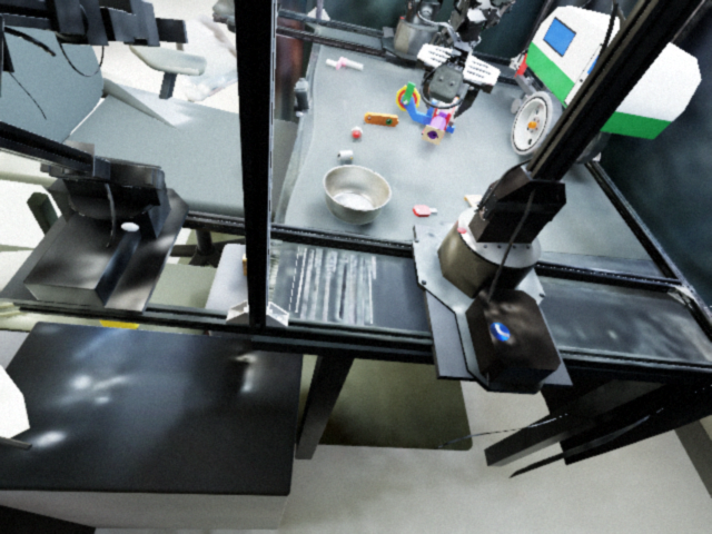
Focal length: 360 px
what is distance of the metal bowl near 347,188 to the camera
About 66.9 centimetres
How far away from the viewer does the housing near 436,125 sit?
About 78.8 centimetres
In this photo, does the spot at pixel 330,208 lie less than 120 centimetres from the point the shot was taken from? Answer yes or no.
Yes
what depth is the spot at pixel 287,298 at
About 49.8 centimetres
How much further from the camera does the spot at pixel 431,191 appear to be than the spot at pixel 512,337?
About 29.1 centimetres
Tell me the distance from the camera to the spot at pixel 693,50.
About 71.6 centimetres
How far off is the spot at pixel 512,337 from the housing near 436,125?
About 53.3 centimetres
